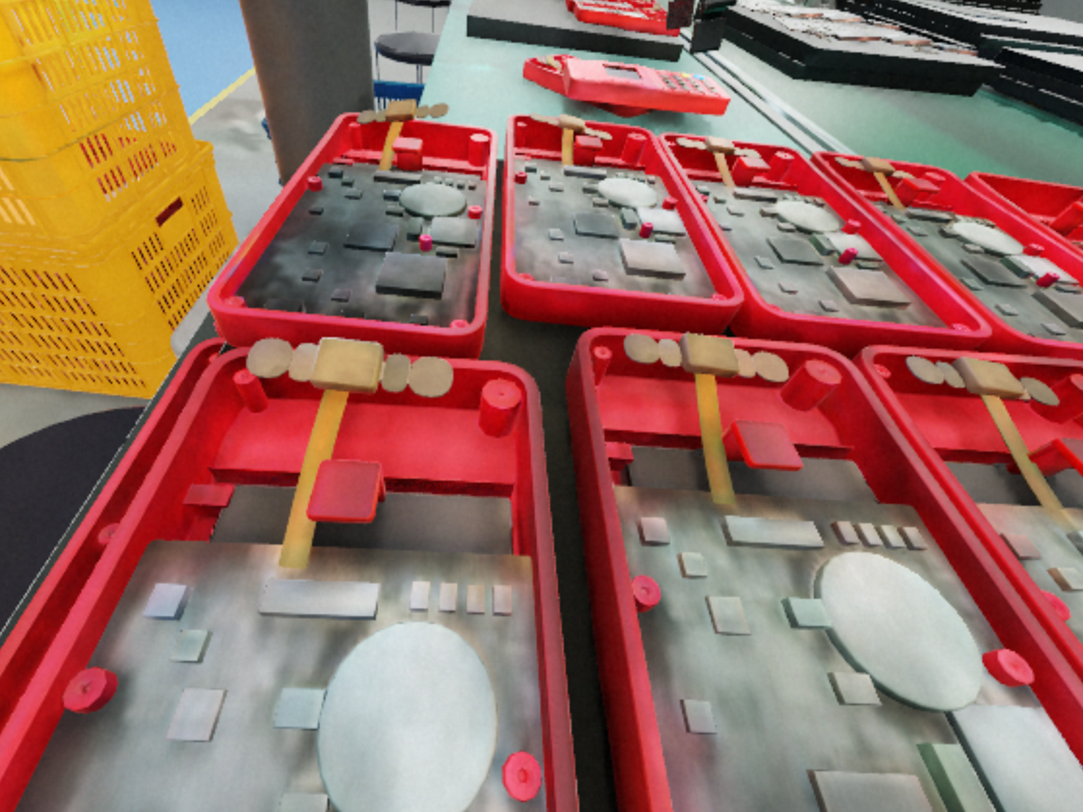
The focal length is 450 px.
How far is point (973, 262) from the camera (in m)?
0.146
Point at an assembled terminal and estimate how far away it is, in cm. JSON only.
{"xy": [591, 78], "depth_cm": 33.6}
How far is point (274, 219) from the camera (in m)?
0.122
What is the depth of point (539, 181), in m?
0.159
